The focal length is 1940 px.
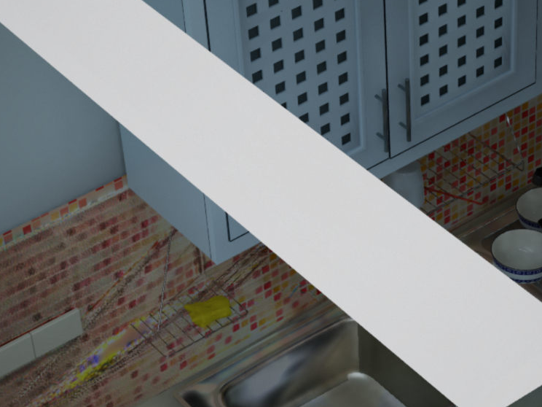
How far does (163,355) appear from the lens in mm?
4186

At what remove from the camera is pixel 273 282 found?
4499 millimetres

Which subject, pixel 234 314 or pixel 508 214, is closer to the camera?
pixel 234 314

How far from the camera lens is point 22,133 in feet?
12.56

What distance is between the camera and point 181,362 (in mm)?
4438

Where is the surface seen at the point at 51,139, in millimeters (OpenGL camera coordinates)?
(-438, 127, -3884)

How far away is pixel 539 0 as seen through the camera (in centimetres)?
405.0

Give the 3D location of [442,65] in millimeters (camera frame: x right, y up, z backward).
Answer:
(351, 283, -3971)

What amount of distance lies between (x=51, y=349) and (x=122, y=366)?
0.23 metres

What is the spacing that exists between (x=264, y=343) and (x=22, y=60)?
1.10 m

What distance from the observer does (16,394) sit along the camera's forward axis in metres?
4.17

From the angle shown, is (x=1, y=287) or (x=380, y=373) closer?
(x=1, y=287)

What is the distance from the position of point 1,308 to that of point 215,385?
0.64 metres

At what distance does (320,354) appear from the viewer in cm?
459.4

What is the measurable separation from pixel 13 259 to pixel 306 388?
95.0 centimetres

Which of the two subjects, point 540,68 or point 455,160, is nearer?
point 540,68

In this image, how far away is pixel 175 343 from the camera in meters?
4.39
